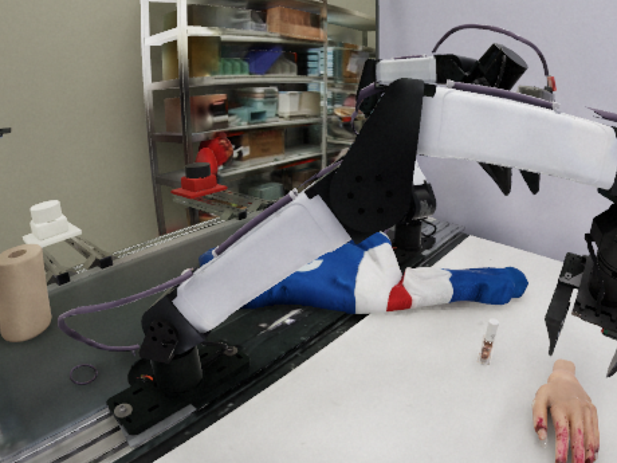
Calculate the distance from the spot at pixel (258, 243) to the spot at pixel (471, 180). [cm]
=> about 86.8 cm
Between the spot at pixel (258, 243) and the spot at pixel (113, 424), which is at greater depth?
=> the spot at pixel (113, 424)
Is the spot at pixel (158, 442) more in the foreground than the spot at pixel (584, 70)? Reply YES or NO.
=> YES
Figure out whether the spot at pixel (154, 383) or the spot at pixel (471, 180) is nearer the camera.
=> the spot at pixel (154, 383)
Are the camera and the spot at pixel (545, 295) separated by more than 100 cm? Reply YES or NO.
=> NO
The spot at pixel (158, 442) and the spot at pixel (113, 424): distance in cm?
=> about 6.5 cm
